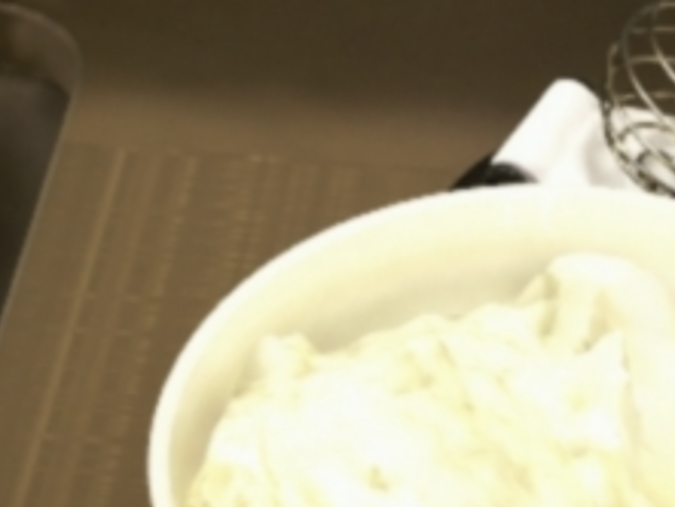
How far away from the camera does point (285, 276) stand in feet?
2.339

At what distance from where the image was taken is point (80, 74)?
879 millimetres

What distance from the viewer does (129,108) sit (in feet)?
2.847

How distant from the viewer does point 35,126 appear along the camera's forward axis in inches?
36.36

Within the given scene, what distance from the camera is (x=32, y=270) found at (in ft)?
2.687

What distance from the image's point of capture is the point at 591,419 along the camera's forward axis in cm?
68.1

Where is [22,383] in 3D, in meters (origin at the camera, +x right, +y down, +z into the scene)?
(-0.076, 0.031, 0.788)

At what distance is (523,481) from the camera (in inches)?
26.11

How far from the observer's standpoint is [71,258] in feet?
2.698

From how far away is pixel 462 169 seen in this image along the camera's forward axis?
846mm

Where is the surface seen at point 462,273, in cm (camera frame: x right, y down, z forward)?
(2.8, 0.4, 73.7)
